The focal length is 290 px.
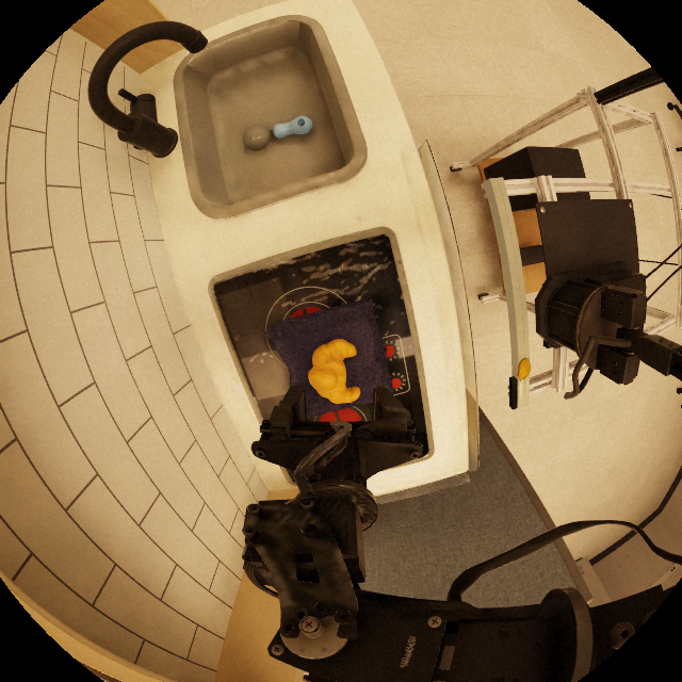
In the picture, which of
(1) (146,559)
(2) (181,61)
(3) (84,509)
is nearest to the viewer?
(3) (84,509)

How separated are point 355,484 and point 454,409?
0.231m

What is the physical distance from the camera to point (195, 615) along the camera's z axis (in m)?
0.132

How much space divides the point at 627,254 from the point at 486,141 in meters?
0.767

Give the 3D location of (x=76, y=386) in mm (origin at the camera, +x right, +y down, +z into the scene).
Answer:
(-167, 29, 124)

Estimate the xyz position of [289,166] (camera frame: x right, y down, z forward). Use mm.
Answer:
(-60, -202, 286)

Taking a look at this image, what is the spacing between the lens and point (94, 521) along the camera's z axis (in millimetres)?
101

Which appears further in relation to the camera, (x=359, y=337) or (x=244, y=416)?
(x=244, y=416)

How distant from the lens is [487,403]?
3.512 feet

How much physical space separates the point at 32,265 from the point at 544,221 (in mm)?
483

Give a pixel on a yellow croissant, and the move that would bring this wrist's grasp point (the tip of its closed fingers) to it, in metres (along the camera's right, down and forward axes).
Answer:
[329, 383], offset (-0.008, -0.007, 0.031)

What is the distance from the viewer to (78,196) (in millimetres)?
132

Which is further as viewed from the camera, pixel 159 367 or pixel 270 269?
pixel 270 269

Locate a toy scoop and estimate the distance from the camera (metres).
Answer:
[257,134], 0.256 metres

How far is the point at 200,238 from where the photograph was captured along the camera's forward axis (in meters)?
0.252

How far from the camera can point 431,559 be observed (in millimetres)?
342

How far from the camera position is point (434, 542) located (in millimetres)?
370

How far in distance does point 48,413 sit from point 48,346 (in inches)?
1.58

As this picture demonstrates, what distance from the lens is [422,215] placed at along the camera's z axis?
0.244m
